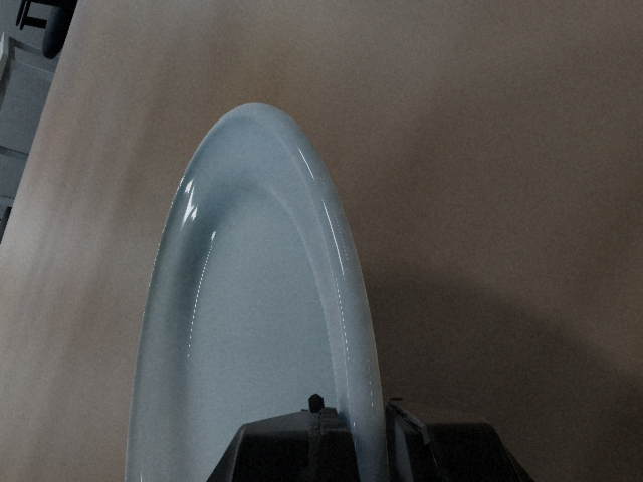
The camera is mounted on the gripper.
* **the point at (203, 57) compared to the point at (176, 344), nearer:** The point at (176, 344).
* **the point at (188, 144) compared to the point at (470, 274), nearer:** The point at (470, 274).
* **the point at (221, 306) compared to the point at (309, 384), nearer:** The point at (309, 384).
